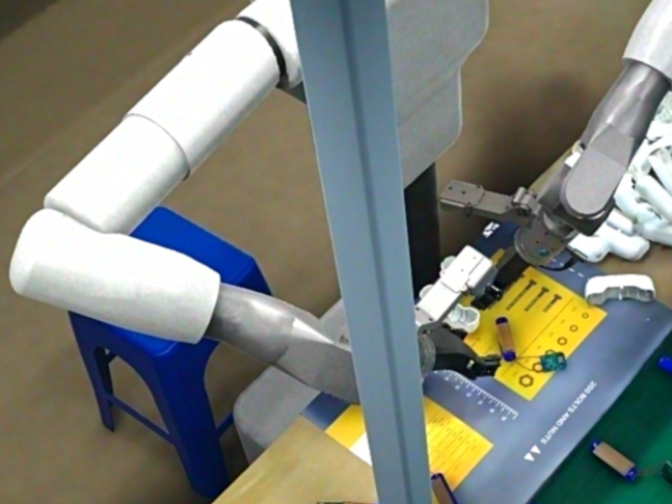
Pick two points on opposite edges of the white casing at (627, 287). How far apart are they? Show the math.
True span ≈ 9.5 cm
Edges: (584, 291), (653, 286)
Apparent span = √((653 − 584)² + (291 − 286)²) = 69 px
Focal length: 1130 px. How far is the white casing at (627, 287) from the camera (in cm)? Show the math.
Distance = focal length × true span ÷ apparent span = 1130 × 9.5 ÷ 69 = 155.6 cm
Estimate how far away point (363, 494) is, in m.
1.476
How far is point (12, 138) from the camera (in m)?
3.078
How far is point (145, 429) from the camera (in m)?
2.458
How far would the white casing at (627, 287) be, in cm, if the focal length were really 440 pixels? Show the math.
Distance = focal length × true span ÷ apparent span = 440 × 9.5 ÷ 69 = 60.6 cm
